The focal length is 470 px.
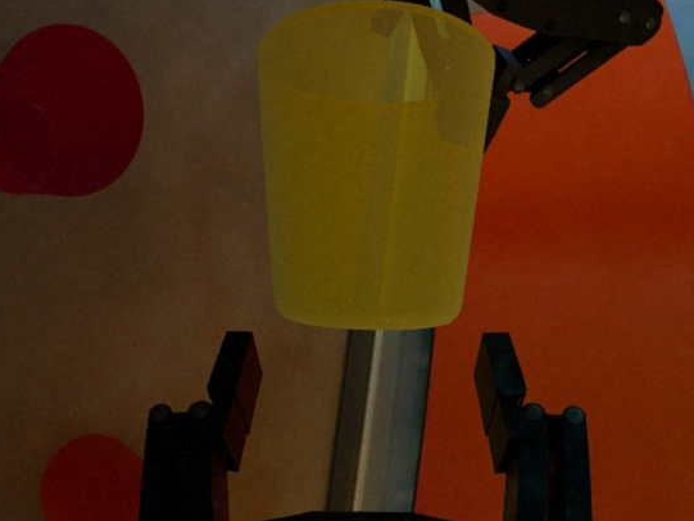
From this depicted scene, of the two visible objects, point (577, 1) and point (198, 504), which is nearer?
point (198, 504)

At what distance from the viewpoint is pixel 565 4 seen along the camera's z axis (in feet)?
0.36

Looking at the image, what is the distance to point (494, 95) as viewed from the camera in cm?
13.7

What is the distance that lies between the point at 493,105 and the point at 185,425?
12.7 cm

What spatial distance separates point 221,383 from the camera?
110mm

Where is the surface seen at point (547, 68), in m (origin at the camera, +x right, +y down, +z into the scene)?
(0.062, -0.060, 0.130)

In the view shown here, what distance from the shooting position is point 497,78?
0.13 meters

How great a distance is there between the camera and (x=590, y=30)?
0.12m

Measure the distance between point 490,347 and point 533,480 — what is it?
0.126ft

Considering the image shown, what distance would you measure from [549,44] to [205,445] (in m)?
0.15

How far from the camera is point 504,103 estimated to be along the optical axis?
138mm

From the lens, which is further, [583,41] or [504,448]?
[583,41]

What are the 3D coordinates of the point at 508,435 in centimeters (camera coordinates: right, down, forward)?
(3.5, 3.9, 9.5)

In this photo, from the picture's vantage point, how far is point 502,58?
0.433 feet

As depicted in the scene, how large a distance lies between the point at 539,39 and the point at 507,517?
13.7cm

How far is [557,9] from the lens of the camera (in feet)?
0.36
